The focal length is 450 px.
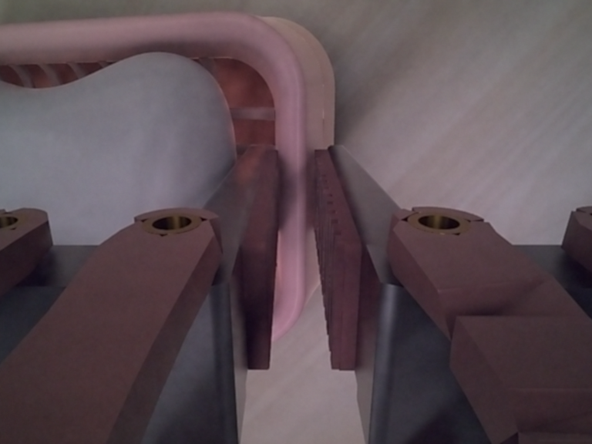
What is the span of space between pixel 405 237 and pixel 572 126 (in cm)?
11.8

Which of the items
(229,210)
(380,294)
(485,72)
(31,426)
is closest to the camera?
(31,426)

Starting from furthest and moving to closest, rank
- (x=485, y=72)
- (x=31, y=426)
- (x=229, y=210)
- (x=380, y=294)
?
(x=485, y=72) → (x=229, y=210) → (x=380, y=294) → (x=31, y=426)

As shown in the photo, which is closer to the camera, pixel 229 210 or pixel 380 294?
pixel 380 294

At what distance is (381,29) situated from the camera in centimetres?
13.8

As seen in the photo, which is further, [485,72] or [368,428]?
[485,72]

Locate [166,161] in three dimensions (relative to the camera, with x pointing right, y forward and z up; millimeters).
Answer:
(-26, 91, 12)

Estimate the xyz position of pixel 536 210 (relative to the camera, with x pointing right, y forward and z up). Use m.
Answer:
(0.073, 0.142, 0.003)

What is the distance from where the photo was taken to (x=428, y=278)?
35mm

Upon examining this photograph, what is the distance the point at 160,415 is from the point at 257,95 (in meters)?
0.099

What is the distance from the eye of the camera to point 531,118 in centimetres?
13.5

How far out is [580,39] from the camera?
128 millimetres

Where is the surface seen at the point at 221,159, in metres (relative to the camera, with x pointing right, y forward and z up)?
(-0.016, 0.097, 0.014)

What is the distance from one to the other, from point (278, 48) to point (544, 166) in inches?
3.57

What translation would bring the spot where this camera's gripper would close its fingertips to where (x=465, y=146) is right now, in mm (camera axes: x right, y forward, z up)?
(52, 32, 15)

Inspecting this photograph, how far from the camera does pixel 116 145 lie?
91mm

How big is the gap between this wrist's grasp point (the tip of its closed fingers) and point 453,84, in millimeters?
64

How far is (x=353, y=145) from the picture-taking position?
5.87 inches

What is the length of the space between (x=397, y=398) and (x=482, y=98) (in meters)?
0.114

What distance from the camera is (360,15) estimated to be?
139 millimetres

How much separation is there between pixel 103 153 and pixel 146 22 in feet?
0.102

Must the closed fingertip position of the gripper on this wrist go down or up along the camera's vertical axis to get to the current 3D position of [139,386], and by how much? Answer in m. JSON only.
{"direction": "down", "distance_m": 0.017}

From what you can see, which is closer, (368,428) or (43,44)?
(368,428)

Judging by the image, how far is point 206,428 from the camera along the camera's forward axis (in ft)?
0.161

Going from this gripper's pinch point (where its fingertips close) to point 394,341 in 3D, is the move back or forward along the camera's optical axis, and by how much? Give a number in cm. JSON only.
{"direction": "back", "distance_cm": 6.4}

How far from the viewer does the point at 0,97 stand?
0.099 metres

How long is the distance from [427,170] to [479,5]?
0.049 m
